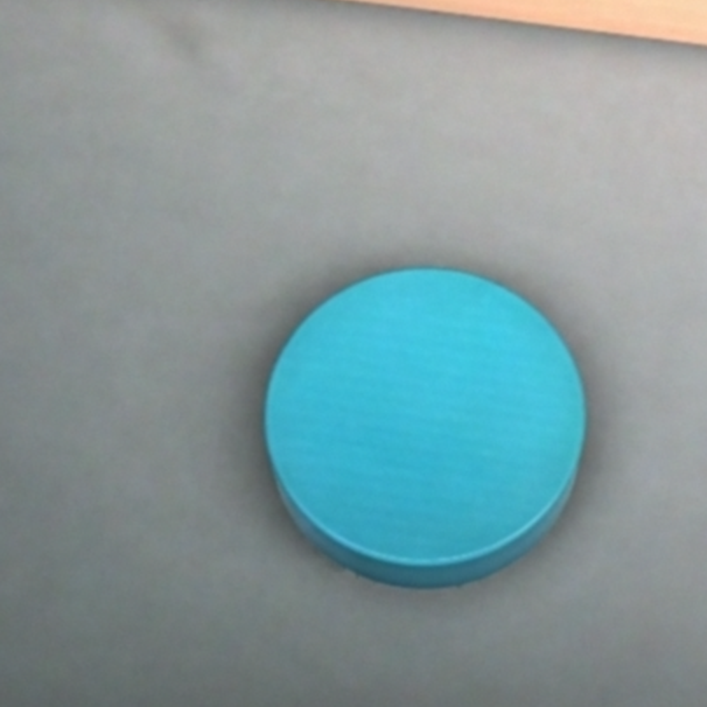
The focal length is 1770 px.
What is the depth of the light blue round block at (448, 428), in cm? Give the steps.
Real span ≈ 5.1 cm
Edge pixels: (264, 428), (586, 428)
Span in the image = 586 - 264 = 322 px
Distance from the camera = focal length · real span / span in the image = 1770 · 5.1 / 322 = 28.0 cm
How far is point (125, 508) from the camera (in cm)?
29.2
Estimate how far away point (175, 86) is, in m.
0.320
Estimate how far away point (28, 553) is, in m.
0.289
